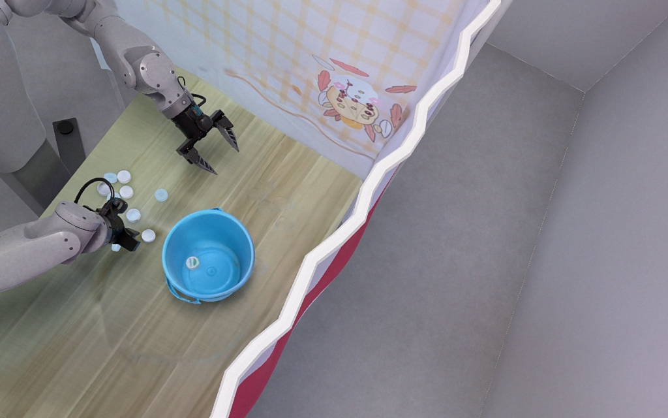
Q1. Which is further into the scene, the point at (34, 198) or the point at (111, 42)?
A1. the point at (34, 198)

Q2. Report the depth value at the point at (0, 131). (in cm)
A2. 109 cm

Q3. Say the depth of the blue plastic bucket @ (188, 238). (in cm)
A3. 130 cm

Q4. Please report the distance between the lens and the point at (121, 230). (in cm)
A4. 111 cm

Q5. What's the camera's distance to the point at (165, 113)? (in cm)
A5. 116 cm

Q6. Work out how far the blue plastic bucket @ (188, 238) is from the point at (0, 131). (in cm)
A6. 45 cm

Q7. Give me the depth of the point at (174, 117). (in cm)
A7. 117 cm

Q8. Distance of the point at (192, 112) from the lens? (in cm)
A8. 117 cm

